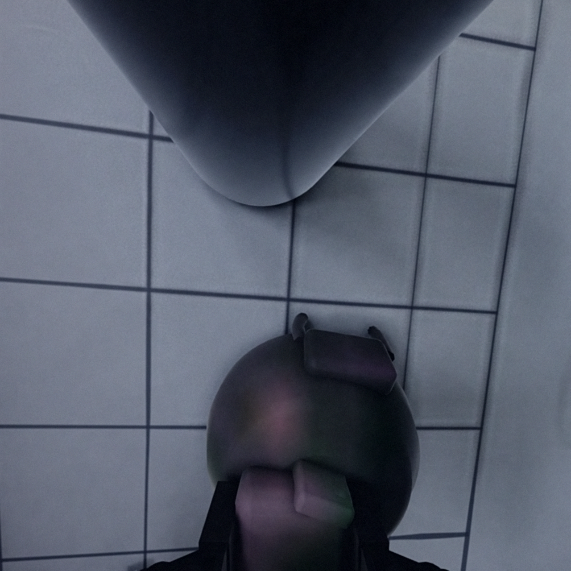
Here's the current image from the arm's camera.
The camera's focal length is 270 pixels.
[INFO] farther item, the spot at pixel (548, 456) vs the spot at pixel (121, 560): the spot at pixel (548, 456)
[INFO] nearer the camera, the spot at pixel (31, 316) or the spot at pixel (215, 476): the spot at pixel (215, 476)
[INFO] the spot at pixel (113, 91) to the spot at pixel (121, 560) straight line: 230 mm
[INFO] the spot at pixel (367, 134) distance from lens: 133 mm
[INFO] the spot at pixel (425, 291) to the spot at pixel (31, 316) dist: 194 mm
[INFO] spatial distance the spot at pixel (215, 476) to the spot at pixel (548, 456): 205 mm
